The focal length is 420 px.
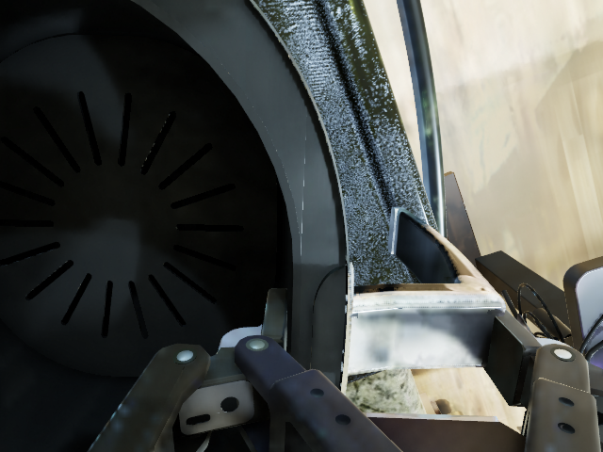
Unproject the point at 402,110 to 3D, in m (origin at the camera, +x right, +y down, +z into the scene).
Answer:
(0.293, -0.334, 1.218)

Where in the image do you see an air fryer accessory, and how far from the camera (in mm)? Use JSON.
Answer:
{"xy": [107, 208], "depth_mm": 243}

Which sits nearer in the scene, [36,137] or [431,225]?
[36,137]

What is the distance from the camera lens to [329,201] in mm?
123

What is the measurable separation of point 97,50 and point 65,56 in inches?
0.68

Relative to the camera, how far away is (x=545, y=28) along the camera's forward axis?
116.7 cm

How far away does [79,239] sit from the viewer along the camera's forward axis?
0.25m

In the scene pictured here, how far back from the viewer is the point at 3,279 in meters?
0.25

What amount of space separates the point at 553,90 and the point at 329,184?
1355 millimetres

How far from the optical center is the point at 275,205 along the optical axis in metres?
0.25

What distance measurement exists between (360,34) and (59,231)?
0.21 m

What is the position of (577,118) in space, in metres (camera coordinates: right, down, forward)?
(0.805, -0.315, 1.228)

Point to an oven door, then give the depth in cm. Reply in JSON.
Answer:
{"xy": [413, 46], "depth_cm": 33.5}

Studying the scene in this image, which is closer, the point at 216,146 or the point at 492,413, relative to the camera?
the point at 216,146

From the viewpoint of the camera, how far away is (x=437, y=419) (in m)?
0.09

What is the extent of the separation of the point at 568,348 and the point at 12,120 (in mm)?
271

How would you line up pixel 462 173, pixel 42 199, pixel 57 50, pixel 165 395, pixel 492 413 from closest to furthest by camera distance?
1. pixel 165 395
2. pixel 57 50
3. pixel 42 199
4. pixel 462 173
5. pixel 492 413

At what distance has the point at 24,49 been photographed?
0.716 feet

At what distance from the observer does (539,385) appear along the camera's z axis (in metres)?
0.09
